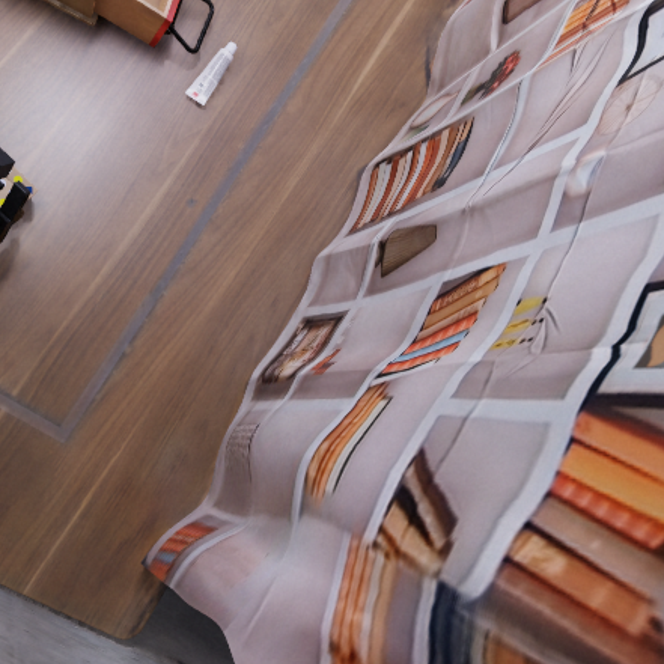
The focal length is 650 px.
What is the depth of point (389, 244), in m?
0.933
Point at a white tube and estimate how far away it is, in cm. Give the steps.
Pixel: (216, 70)
Opposite edges: (194, 99), (230, 51)
Size in the image = √((230 − 194)² + (99 − 51)²) = 60 px
Physical size ≈ 10.1 cm
Distance from the camera = focal length × physical size / size in the image = 650 × 10.1 / 60 = 109.4 cm
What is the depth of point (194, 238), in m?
1.068
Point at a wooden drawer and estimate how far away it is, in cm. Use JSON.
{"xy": [137, 8], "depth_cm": 96.1}
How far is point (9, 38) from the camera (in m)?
0.956
